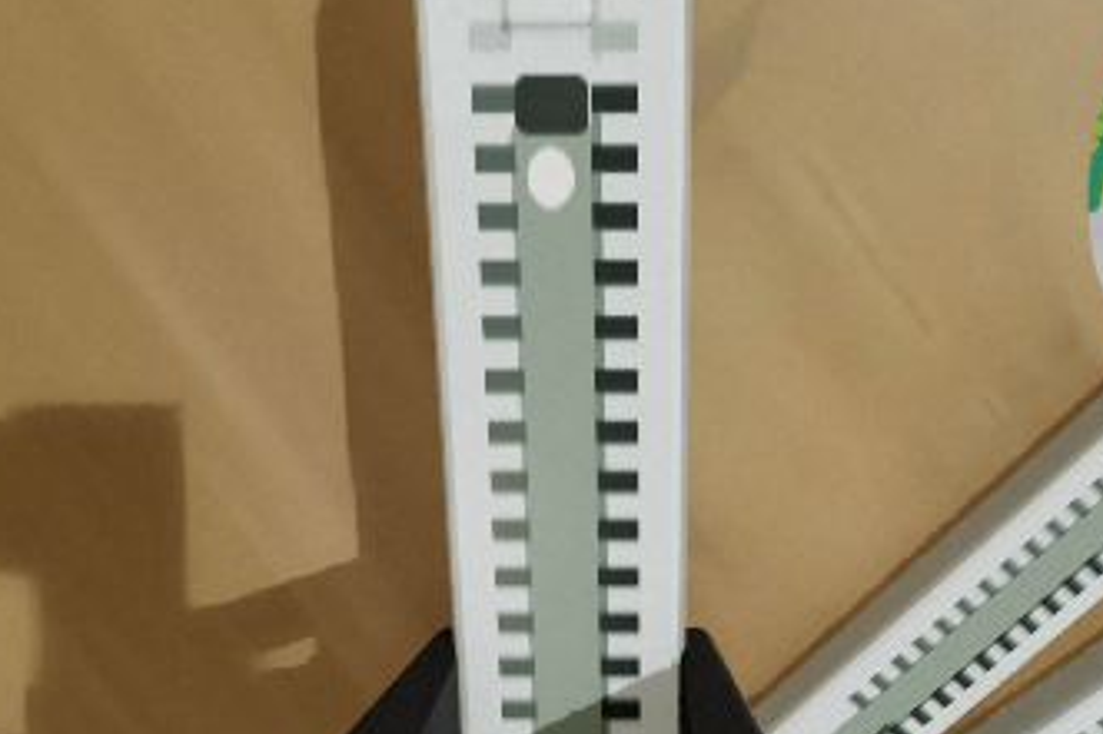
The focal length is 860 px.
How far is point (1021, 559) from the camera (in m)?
0.138
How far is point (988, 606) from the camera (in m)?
0.140
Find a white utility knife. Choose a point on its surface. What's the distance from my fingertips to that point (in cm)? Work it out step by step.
Where the fingertips would meet: pixel (576, 668), depth ≈ 9.4 cm
White utility knife: pixel (553, 171), depth ≈ 7.1 cm
Ahead = object depth - fingertip depth = 7.1 - 9.4 = -2.3 cm
Right of the fingertips ≈ 0.0 cm
Down from the fingertips ≈ -5.0 cm
Straight-line distance = √(ahead² + right² + down²) = √((-2.3)² + 0.0² + (-5.0)²) = 5.5 cm
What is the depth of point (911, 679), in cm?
14.4
